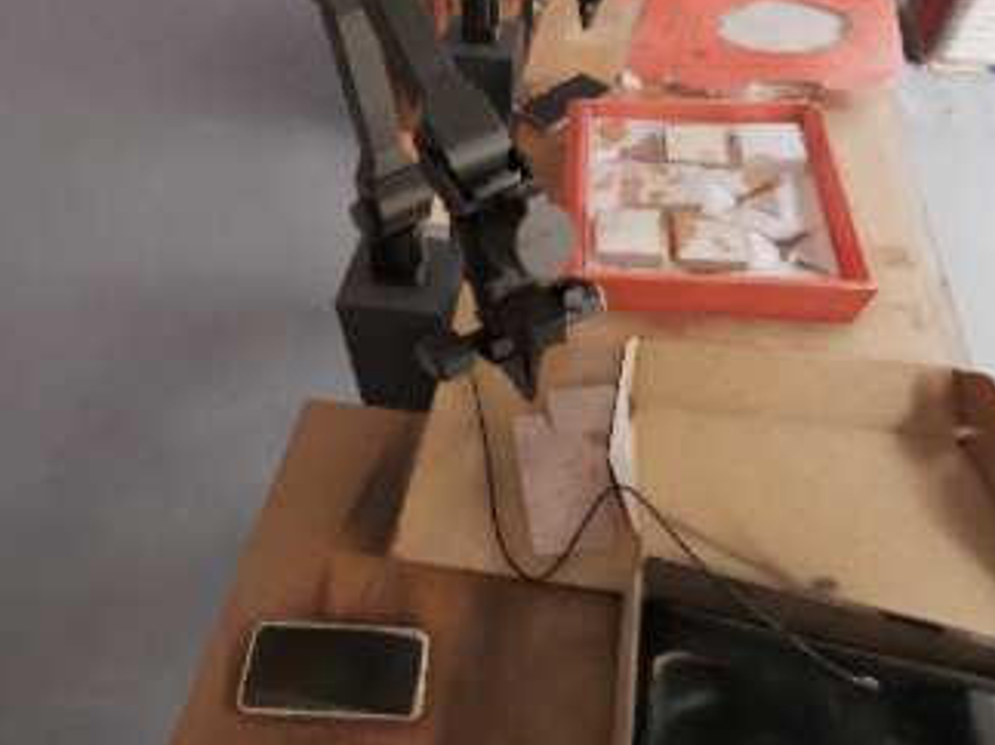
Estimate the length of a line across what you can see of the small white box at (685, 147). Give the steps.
Actual span ≈ 8.5 cm
Opposite edges: (662, 147), (723, 147)
Apparent span = 723 - 662 = 61 px
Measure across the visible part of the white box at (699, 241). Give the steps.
Actual span ≈ 8.5 cm
Opposite edges: (674, 240), (744, 244)
Apparent span = √((744 - 674)² + (244 - 240)²) = 70 px
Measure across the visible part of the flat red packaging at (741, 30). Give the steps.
Actual span ≈ 43.3 cm
Opposite edges: (637, 30), (899, 30)
Apparent span = 899 - 637 = 262 px
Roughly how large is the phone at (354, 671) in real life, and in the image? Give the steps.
Actual span ≈ 16.0 cm
Opposite edges: (247, 666), (424, 675)
Apparent span = √((424 - 247)² + (675 - 666)²) = 177 px
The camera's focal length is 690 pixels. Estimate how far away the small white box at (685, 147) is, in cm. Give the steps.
Depth = focal length × actual span / apparent span = 690 × 8.5 / 61 = 96.1 cm
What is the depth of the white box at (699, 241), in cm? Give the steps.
Depth = focal length × actual span / apparent span = 690 × 8.5 / 70 = 83.8 cm
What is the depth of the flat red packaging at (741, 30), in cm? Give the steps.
Depth = focal length × actual span / apparent span = 690 × 43.3 / 262 = 114.0 cm
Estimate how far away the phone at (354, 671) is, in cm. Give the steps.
Depth = focal length × actual span / apparent span = 690 × 16.0 / 177 = 62.4 cm
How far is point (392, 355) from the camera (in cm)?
95.2
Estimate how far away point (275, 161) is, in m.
2.195
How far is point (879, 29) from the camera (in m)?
1.163
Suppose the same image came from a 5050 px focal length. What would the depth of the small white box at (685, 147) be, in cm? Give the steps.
Depth = focal length × actual span / apparent span = 5050 × 8.5 / 61 = 703.7 cm
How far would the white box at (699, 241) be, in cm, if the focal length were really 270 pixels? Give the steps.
Depth = focal length × actual span / apparent span = 270 × 8.5 / 70 = 32.8 cm
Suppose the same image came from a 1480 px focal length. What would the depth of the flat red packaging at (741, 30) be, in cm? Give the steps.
Depth = focal length × actual span / apparent span = 1480 × 43.3 / 262 = 244.6 cm
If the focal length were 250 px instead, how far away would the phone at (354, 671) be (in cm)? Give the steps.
Depth = focal length × actual span / apparent span = 250 × 16.0 / 177 = 22.6 cm
